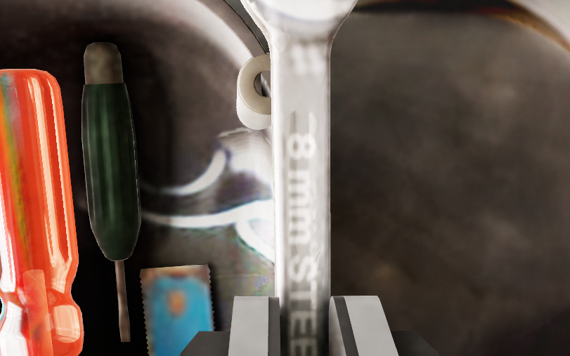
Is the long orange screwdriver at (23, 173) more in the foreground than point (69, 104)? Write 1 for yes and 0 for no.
1
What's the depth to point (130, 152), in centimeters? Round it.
19 centimeters
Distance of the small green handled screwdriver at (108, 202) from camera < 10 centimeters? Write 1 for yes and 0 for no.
0
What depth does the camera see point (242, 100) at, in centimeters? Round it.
13 centimeters
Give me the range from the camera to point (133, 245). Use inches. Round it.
8 inches
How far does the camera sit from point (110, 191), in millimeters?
184 millimeters
